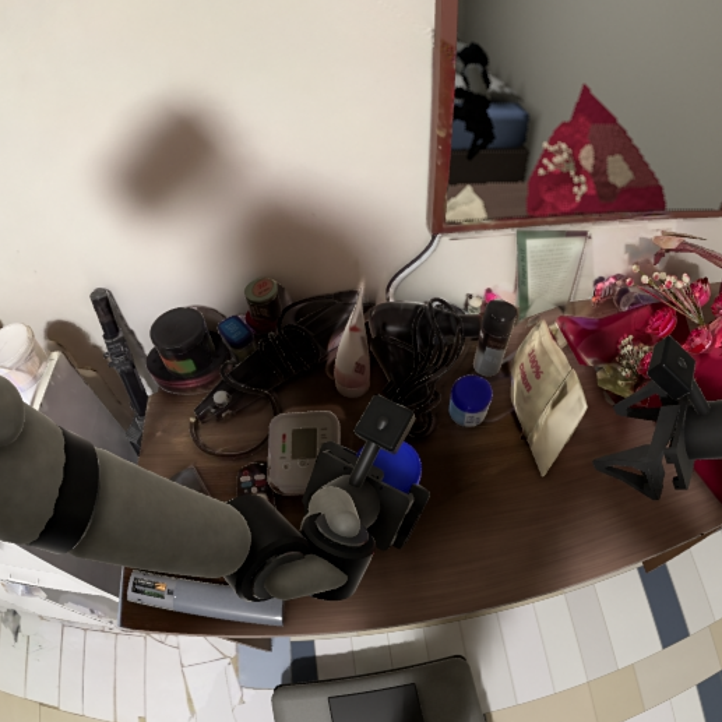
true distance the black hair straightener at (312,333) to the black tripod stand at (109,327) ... 13.3 in
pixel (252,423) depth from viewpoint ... 26.4 in
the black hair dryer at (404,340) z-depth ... 27.0 in
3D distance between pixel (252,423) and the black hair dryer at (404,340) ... 10.2 in
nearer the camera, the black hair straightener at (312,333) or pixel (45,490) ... pixel (45,490)
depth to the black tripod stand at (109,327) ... 26.8 in
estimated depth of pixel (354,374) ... 25.5 in
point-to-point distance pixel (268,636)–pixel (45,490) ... 16.6 in
